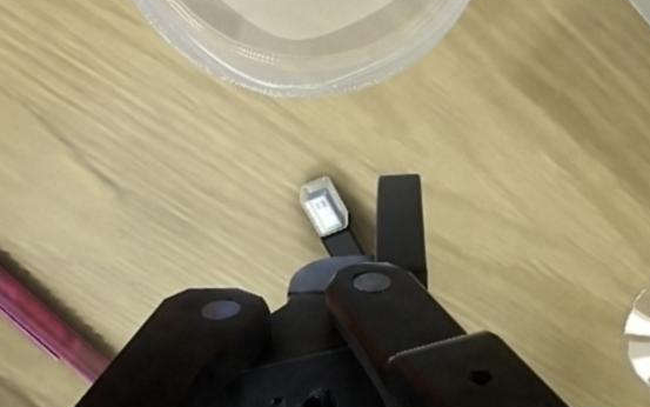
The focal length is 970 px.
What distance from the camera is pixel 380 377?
10.7 centimetres

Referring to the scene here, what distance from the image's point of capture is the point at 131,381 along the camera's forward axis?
10.6 cm

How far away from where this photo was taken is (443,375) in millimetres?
96

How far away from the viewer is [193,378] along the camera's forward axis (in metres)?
0.106

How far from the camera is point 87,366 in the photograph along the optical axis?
36.4cm

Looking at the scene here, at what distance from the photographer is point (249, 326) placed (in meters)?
0.115

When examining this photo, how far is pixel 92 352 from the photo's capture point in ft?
1.200

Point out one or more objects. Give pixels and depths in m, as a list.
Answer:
- black usb stick (333,237): 0.331 m
- pink pen (25,307): 0.352 m

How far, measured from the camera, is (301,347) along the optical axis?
0.392ft
